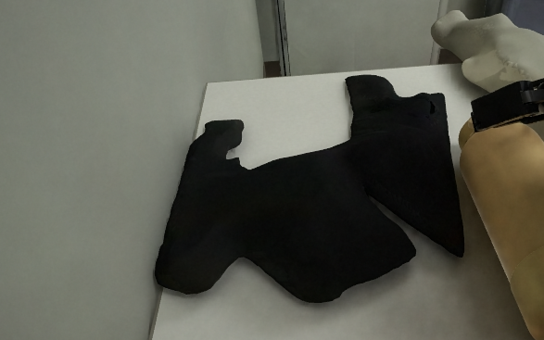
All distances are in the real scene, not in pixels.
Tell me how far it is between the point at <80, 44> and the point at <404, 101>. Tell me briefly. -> Somewhere around 383 mm.
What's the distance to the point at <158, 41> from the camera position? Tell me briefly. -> About 489 mm from the camera.
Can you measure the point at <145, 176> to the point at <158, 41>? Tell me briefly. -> About 176 mm, straight-line.
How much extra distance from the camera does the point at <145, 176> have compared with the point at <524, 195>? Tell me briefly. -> Roughly 84 mm farther from the camera.
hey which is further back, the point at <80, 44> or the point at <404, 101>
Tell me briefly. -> The point at <404, 101> sits farther back.
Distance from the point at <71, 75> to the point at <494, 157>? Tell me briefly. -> 372 mm or so.
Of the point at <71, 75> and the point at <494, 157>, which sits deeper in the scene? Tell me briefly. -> The point at <494, 157> is more distant.
